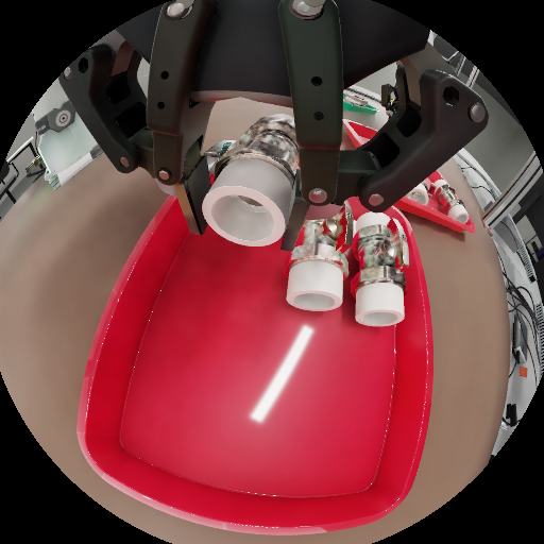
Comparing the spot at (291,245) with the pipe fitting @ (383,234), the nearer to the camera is the spot at (291,245).
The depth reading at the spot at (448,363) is 14.7 cm.
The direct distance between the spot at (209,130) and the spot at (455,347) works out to 53.7 cm.
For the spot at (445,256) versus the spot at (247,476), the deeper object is the spot at (445,256).
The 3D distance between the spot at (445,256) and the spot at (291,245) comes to 29.0 cm.
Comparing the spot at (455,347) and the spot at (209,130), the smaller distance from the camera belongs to the spot at (455,347).
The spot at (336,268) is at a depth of 13.3 cm.
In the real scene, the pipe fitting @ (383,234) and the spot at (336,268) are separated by 6.2 cm, point to point.
